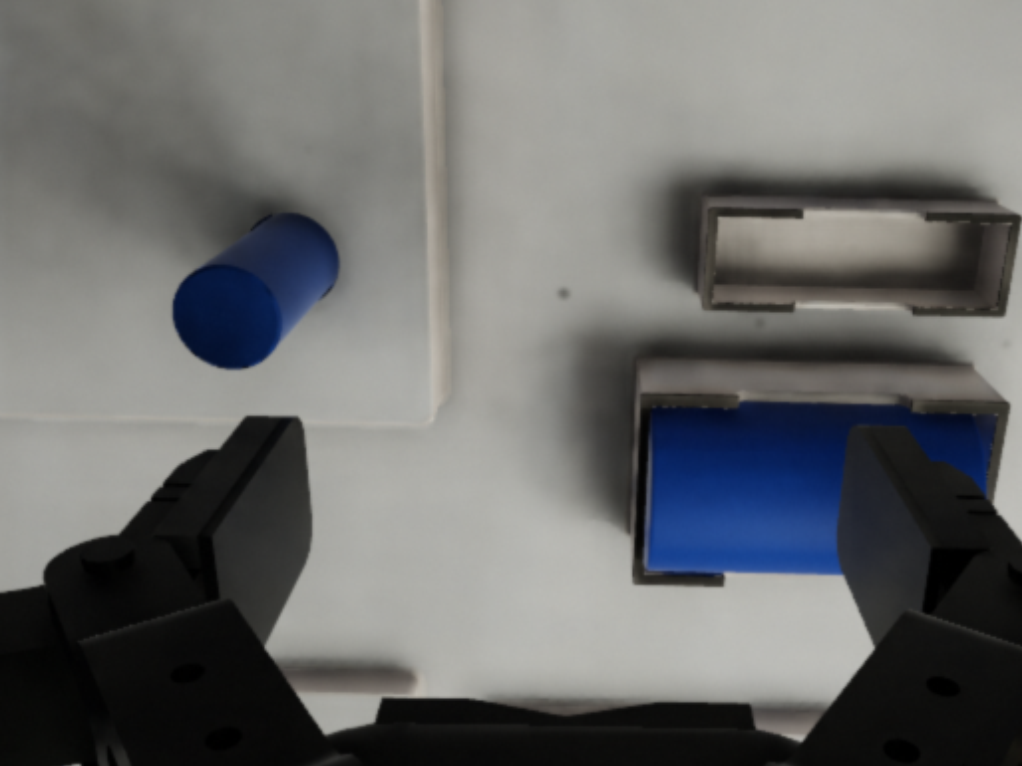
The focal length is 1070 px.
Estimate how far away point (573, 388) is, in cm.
21.2
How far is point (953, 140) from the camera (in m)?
0.193
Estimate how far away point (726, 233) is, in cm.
20.0
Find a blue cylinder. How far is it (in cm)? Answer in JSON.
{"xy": [235, 289], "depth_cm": 15.4}
